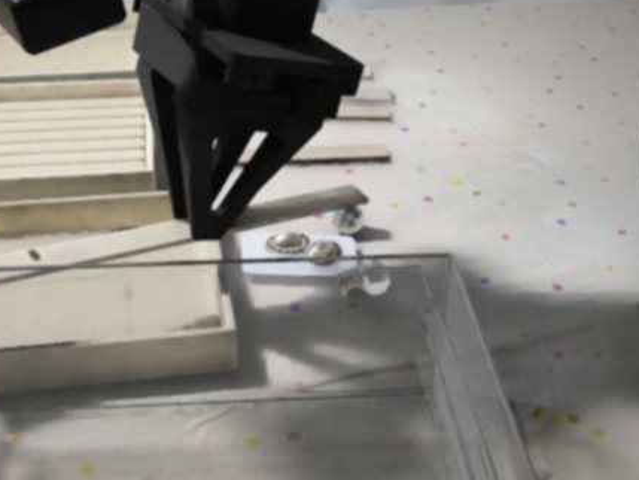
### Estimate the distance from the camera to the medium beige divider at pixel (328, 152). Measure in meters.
0.649 metres

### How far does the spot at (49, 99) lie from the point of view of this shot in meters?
0.682 metres

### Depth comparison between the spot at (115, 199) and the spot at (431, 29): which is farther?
The spot at (431, 29)

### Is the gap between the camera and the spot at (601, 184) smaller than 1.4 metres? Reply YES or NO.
YES

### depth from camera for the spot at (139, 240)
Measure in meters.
0.469 metres

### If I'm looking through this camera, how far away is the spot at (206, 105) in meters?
0.419 metres

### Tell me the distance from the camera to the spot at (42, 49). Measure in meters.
0.384 metres

